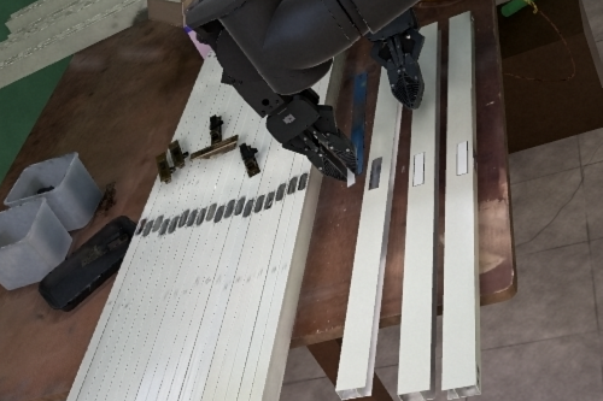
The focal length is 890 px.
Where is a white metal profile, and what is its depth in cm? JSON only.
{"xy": [374, 211], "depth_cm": 132.4}
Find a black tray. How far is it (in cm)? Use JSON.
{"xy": [68, 279], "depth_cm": 167.9}
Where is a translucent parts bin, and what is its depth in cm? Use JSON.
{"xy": [39, 218], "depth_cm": 169.2}
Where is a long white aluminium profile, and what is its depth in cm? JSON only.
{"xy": [132, 394], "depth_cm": 127.5}
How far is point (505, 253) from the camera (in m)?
1.154
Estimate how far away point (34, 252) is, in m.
1.668
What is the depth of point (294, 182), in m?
1.484
